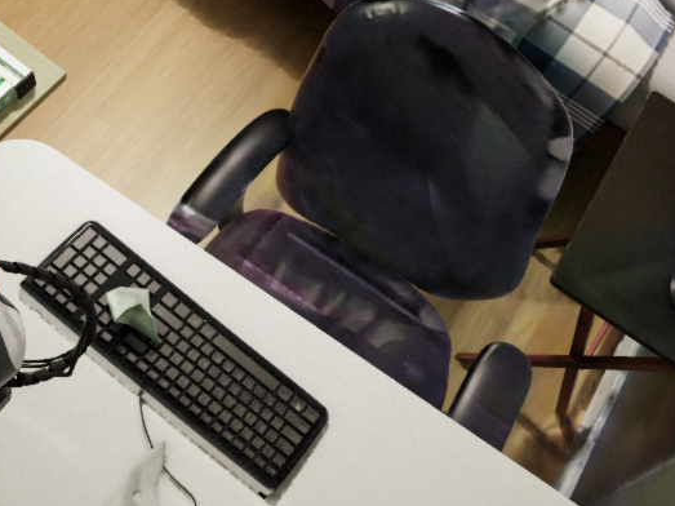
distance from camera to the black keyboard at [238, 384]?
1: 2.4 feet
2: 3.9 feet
2
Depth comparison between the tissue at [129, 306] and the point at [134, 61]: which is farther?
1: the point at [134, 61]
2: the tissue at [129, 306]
1
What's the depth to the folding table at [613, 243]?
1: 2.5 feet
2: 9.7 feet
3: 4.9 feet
3
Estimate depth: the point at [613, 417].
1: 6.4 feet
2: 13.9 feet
1
